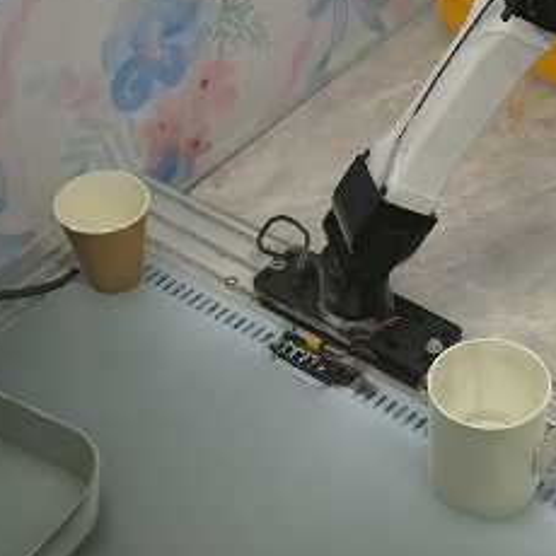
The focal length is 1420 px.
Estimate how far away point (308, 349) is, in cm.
131.7
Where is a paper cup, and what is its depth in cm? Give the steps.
Pixel: (95, 209)
Endpoints: (101, 171), (101, 291)
Apparent span = 291 − 171 = 120 px
True span ≈ 11.3 cm
Depth = focal length × true span ÷ apparent span = 1420 × 11.3 ÷ 120 = 133.7 cm
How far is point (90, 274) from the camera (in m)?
1.335
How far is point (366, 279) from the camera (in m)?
1.237
